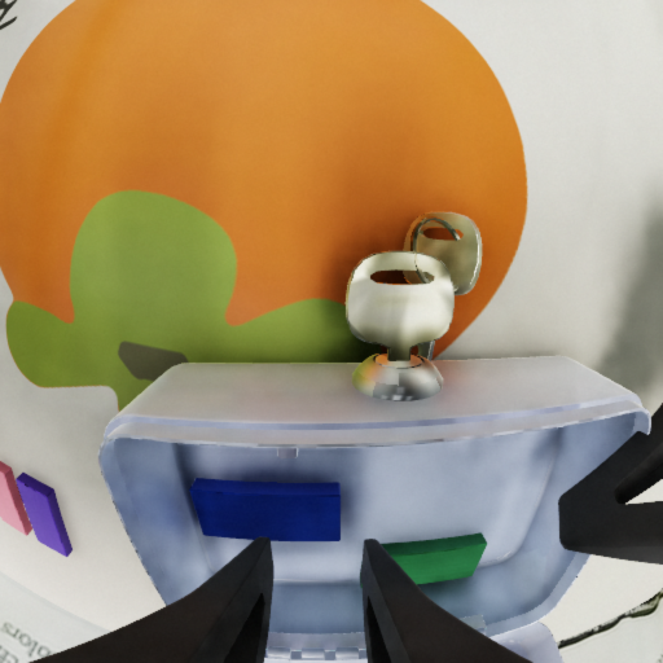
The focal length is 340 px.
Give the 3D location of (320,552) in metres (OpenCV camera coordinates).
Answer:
(-0.004, 0.077, 0.103)

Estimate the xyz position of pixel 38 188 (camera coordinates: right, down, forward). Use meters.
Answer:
(-0.095, -0.046, 0.075)

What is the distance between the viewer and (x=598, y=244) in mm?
85

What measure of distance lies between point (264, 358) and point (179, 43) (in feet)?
0.318

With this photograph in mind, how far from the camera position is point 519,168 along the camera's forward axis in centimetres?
7.9

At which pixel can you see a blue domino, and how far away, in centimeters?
(231, 504), 8.9 centimeters

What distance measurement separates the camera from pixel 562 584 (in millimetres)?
73

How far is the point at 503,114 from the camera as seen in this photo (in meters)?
0.075

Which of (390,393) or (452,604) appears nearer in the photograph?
(390,393)

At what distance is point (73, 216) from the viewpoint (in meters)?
0.079

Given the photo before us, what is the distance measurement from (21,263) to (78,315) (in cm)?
3.2

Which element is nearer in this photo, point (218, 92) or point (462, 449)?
point (218, 92)

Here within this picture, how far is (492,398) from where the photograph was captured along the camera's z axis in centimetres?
6.2

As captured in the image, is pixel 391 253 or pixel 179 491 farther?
pixel 179 491

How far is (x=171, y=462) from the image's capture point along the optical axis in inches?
3.44

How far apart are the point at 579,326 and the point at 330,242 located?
83 millimetres

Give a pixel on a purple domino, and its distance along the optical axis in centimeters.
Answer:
[45,528], 10.2 centimeters

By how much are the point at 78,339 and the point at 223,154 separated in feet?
0.235

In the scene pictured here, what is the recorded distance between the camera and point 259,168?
0.079 metres
